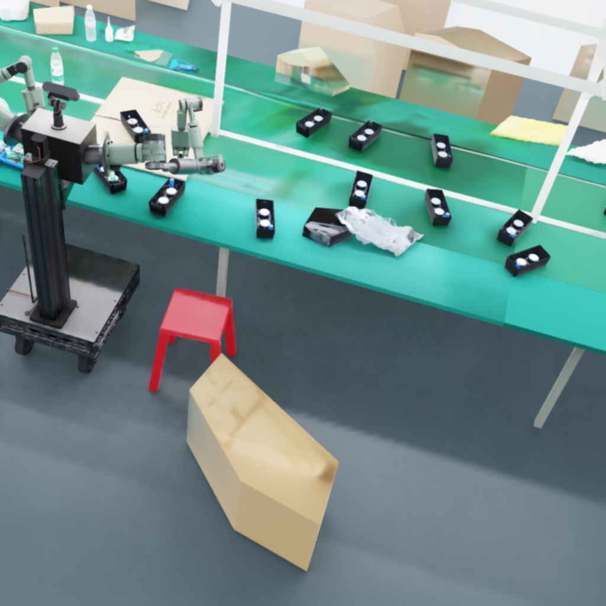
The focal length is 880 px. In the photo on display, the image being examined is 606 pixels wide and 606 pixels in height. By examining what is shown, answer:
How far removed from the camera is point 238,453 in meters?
3.890

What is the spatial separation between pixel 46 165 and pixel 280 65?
76.65 inches

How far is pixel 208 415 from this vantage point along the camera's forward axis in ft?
13.139

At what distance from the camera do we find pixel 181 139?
428.6 centimetres

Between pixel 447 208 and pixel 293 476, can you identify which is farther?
pixel 447 208

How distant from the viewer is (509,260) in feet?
14.378

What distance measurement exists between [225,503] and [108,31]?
2.948 metres

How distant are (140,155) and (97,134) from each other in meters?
0.993

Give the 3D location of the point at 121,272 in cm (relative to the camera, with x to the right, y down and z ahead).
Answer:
(-95.3, -16.0, 462.3)

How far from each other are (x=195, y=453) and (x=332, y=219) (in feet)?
4.391

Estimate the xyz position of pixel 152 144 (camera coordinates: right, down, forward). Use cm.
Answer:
(-65.1, -68.9, 383.2)

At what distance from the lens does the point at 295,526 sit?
3813 mm

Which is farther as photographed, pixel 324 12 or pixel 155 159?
pixel 324 12

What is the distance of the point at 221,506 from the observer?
13.715 ft

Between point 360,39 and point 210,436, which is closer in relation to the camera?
point 210,436

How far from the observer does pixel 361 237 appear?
4.335 meters

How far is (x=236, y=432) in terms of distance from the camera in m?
3.961
